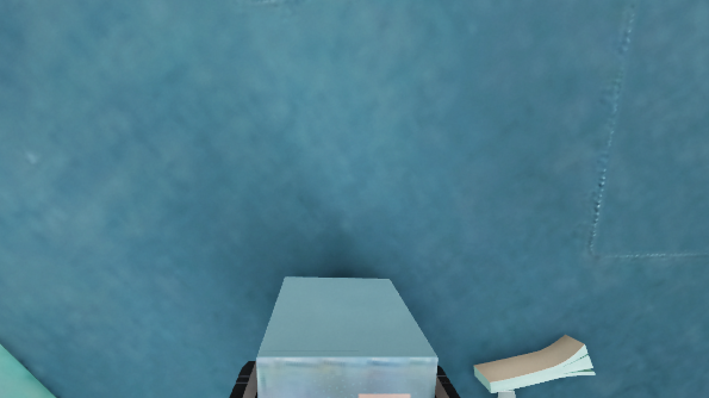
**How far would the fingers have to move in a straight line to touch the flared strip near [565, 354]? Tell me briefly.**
Distance from the fingertips to the flared strip: 18.8 centimetres.

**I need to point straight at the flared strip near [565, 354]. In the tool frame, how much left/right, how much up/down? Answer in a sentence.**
Go 17.5 centimetres right and 3.5 centimetres down.

